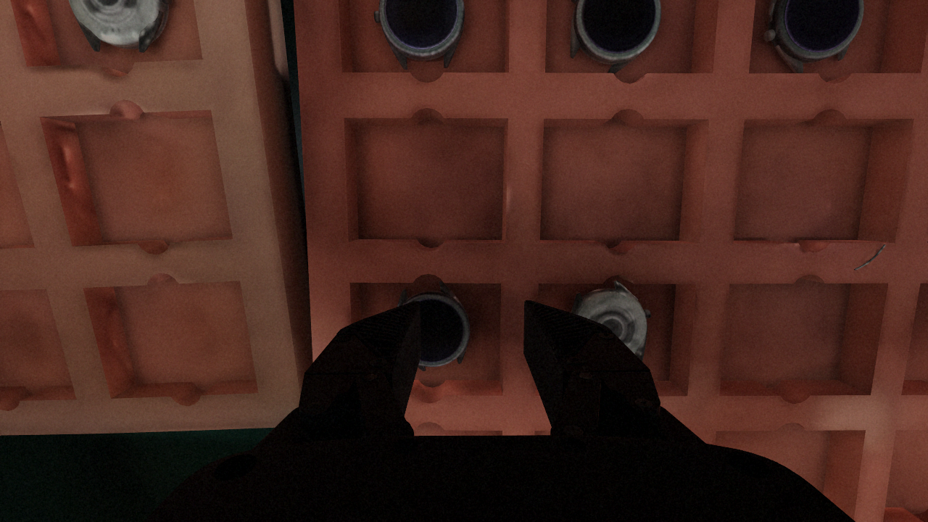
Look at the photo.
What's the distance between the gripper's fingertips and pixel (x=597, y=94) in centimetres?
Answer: 12.5 centimetres.
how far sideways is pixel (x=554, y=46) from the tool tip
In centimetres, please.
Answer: 4.2 centimetres to the right.
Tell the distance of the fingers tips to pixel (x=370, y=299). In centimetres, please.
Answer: 6.4 centimetres.
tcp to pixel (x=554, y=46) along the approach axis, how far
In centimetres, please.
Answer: 3.7 centimetres.
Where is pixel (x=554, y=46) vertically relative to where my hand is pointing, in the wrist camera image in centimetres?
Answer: 13.7 centimetres up.
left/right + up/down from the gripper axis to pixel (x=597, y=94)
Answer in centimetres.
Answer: 5.9 centimetres to the right, 10.9 centimetres up.
